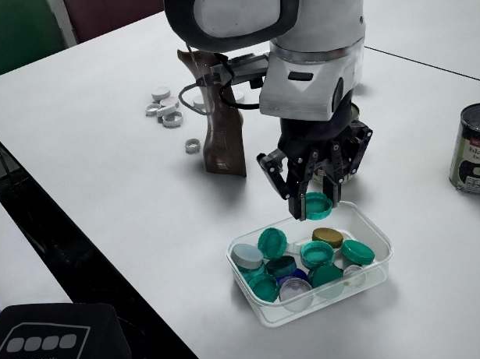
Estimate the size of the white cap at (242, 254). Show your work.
Real size ≈ 3.8 cm
Edges: (231, 251), (262, 261)
Apparent size = √((262 - 231)² + (261 - 251)²) = 33 px
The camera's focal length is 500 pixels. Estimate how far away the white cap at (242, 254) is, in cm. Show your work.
Depth = focal length · real size / apparent size = 500 · 3.8 / 33 = 57.6 cm
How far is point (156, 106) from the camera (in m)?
1.022
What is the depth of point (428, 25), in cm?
115.5
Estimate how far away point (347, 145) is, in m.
0.575
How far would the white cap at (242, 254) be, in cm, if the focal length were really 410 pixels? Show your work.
Depth = focal length · real size / apparent size = 410 · 3.8 / 33 = 47.2 cm
